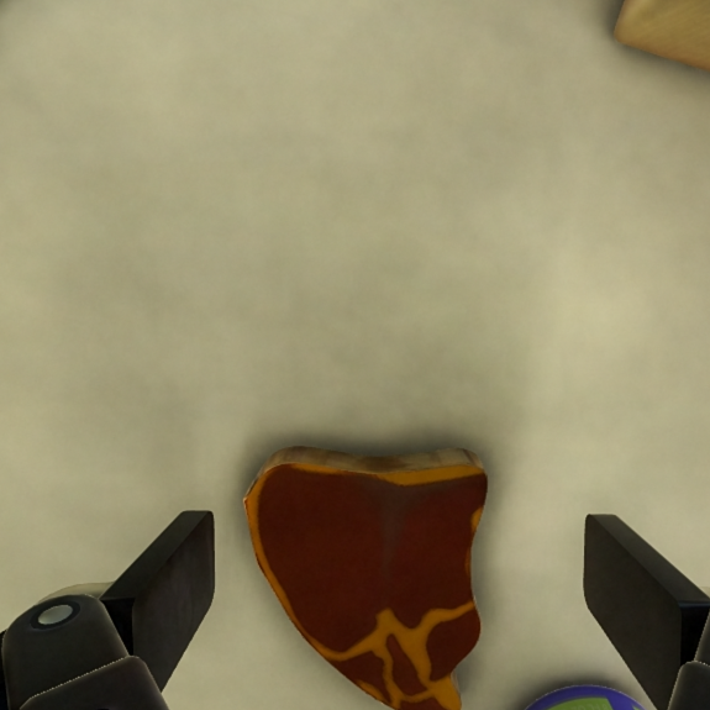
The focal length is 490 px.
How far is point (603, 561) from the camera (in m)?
0.10
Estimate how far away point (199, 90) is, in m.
0.12
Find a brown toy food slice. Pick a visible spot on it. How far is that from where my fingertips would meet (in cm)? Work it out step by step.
Where the fingertips would meet: at (395, 527), depth ≈ 12.8 cm
Brown toy food slice: at (409, 521), depth ≈ 13.2 cm
Forward = object depth − fingertip depth = 13.2 − 12.8 = 0.4 cm
Right of the fingertips ≈ 0.4 cm
Down from the fingertips ≈ 0.0 cm
Straight-line distance = √(forward² + right² + down²) = √(0.4² + 0.4² + 0.0²) = 0.6 cm
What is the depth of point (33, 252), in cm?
12.9
